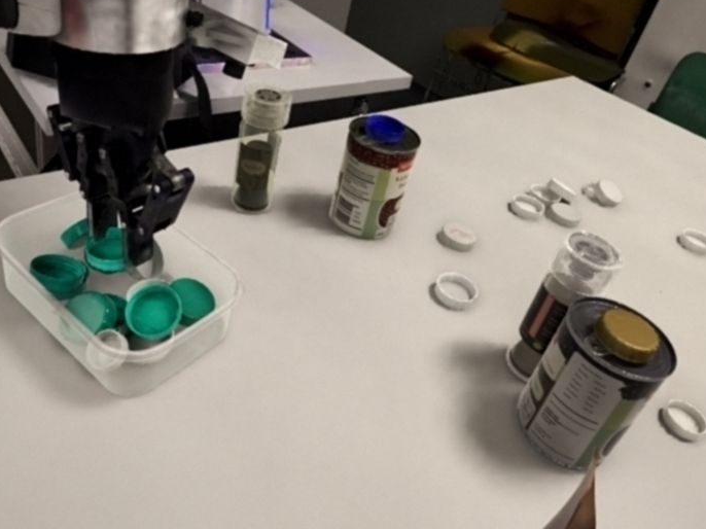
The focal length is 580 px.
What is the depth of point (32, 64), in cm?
70.9
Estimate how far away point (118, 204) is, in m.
0.409
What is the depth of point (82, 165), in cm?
41.3
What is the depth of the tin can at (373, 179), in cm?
58.8
